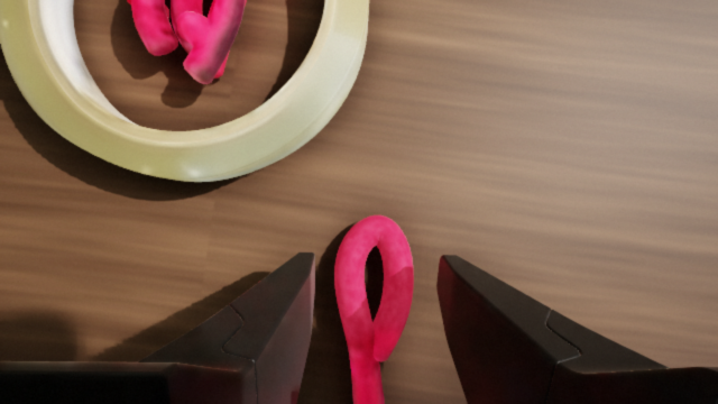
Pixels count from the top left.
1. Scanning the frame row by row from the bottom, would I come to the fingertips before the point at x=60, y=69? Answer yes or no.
Yes
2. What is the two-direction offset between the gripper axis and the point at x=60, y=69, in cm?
Left: 8.2 cm, up: 5.0 cm
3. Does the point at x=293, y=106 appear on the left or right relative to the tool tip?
Left
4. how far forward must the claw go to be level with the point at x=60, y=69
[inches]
0.8 in
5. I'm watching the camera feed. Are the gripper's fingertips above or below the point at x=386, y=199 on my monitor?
Below
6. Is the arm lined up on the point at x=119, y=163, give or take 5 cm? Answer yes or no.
No
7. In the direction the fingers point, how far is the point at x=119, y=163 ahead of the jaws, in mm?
11 mm
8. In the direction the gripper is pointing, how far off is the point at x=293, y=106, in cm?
1.8 cm
